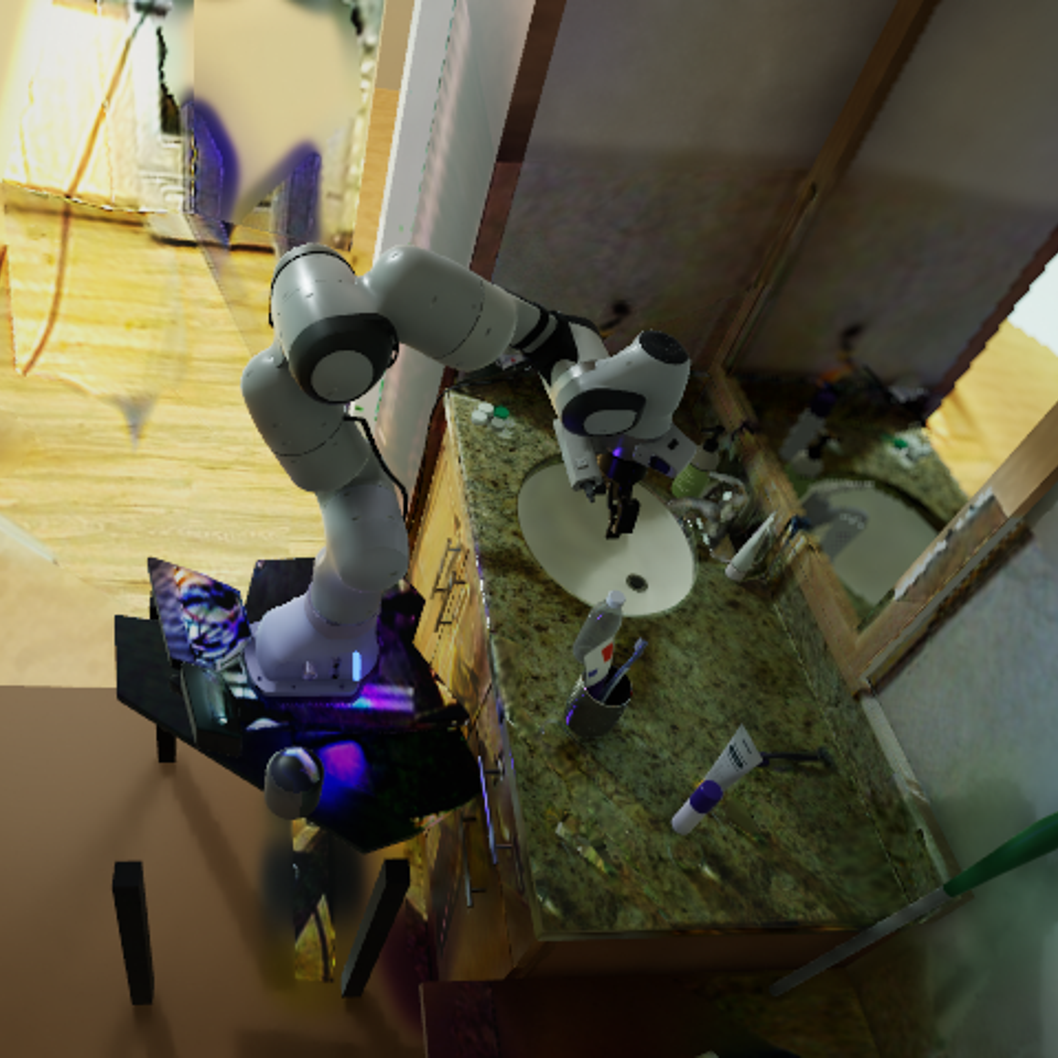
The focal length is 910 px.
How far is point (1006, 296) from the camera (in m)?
1.232
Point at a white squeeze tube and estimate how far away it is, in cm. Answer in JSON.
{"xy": [746, 757], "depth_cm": 129.3}
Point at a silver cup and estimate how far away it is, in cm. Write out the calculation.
Pixel: (591, 721)
Edge pixels: (571, 690), (621, 715)
Span in the image = √((621 − 571)² + (715 − 690)²) = 56 px
Physical span ≈ 8.2 cm
Depth = focal length × physical span / span in the image = 910 × 8.2 / 56 = 133.2 cm
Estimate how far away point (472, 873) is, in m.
1.631
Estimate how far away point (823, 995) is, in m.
1.449
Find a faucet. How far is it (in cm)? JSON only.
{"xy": [715, 534], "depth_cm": 176.5}
